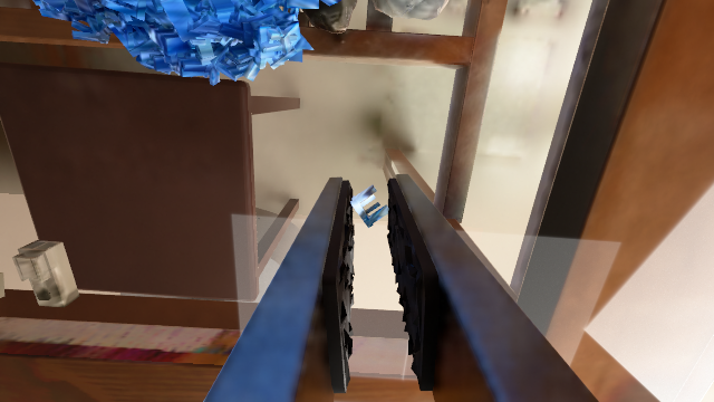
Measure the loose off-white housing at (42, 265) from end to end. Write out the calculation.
Physical size ≈ 3.0 cm
Edge pixels: (34, 241), (56, 306)
Size in pixels = sqrt((56 - 34)^2 + (306 - 241)^2) = 69 px
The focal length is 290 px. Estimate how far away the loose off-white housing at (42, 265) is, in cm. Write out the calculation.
Distance = focal length * physical size / size in pixels = 290 * 3.0 / 69 = 12.6 cm
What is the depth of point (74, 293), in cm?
13.0
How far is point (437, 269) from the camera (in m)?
0.040
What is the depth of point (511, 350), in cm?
2.7
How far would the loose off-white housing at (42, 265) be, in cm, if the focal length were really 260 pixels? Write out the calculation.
Distance = focal length * physical size / size in pixels = 260 * 3.0 / 69 = 11.3 cm
